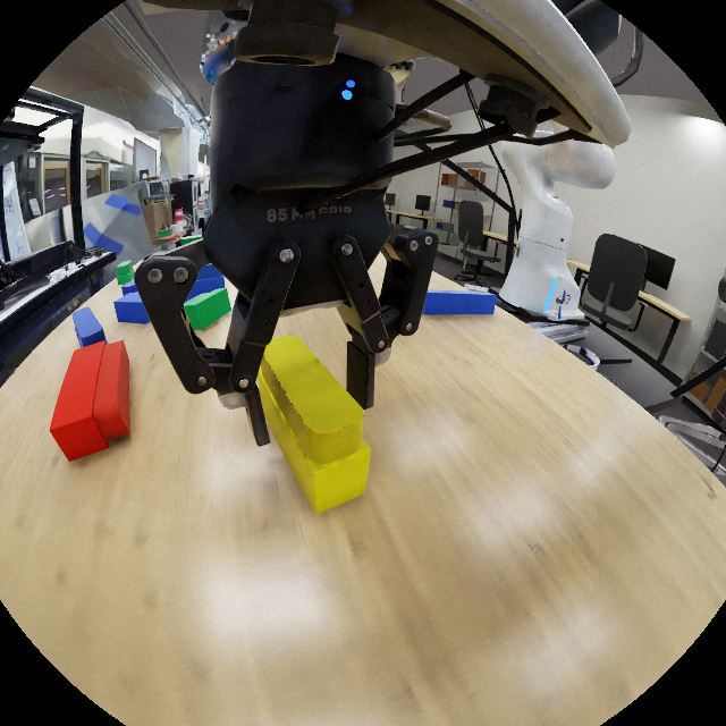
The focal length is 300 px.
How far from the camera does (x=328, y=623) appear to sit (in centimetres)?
9.4

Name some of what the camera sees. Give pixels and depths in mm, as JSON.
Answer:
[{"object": "yellow block", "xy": [289, 382], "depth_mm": 147}, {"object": "red block", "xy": [94, 406], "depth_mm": 146}]

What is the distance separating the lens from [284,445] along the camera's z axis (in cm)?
16.8

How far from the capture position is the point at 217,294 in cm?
33.1

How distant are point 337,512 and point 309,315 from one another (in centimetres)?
27.0

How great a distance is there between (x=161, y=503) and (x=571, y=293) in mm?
727

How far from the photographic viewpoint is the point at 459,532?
0.139 meters

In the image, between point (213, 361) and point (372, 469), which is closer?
point (213, 361)

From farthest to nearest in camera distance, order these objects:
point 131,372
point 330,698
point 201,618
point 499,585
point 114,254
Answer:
1. point 114,254
2. point 131,372
3. point 499,585
4. point 201,618
5. point 330,698

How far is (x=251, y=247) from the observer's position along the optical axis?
100mm

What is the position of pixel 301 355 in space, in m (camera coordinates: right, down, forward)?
(-0.036, -0.004, 0.171)

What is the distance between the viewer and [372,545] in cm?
13.2

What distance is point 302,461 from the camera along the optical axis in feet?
0.451

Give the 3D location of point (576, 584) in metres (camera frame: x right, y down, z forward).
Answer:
(0.117, 0.122, 0.101)

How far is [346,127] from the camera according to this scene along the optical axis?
0.071 m

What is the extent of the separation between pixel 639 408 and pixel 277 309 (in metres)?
0.395

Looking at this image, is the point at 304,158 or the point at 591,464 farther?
the point at 591,464

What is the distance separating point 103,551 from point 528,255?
0.698m
